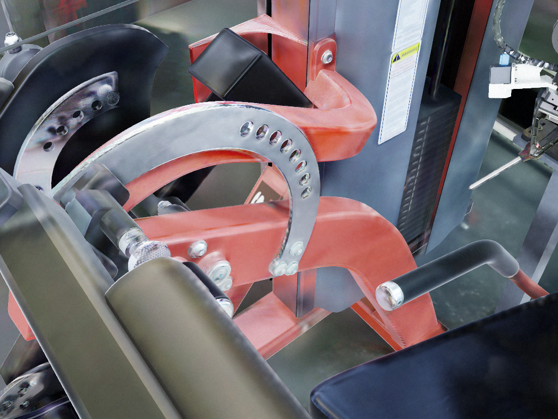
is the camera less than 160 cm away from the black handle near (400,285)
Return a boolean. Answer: true
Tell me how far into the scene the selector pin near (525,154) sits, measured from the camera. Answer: approximately 94.6 cm
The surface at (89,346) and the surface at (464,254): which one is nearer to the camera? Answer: the surface at (89,346)
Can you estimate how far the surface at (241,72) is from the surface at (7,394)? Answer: approximately 52.9 cm
